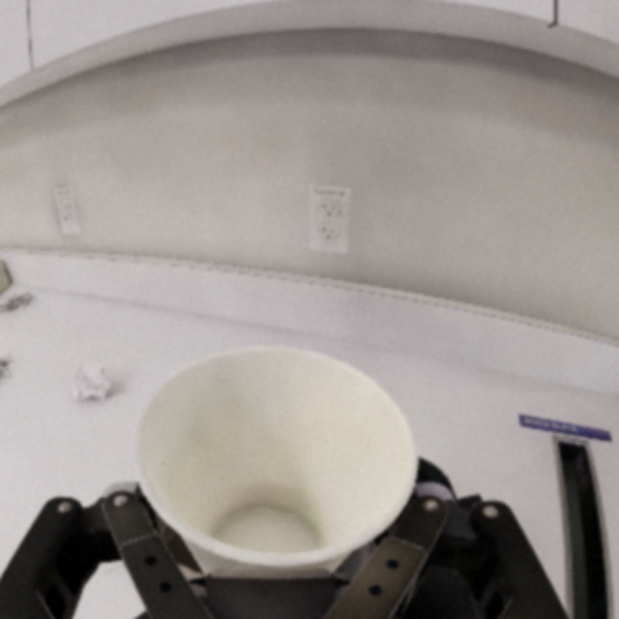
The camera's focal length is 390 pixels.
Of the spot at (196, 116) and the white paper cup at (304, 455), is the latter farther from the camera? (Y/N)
N
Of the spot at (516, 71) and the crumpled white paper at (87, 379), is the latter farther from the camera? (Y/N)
Y
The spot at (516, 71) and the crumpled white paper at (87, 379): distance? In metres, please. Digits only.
0.75
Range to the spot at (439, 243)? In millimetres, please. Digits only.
563
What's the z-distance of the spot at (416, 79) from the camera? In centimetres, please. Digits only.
46
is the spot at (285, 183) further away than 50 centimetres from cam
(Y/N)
Y
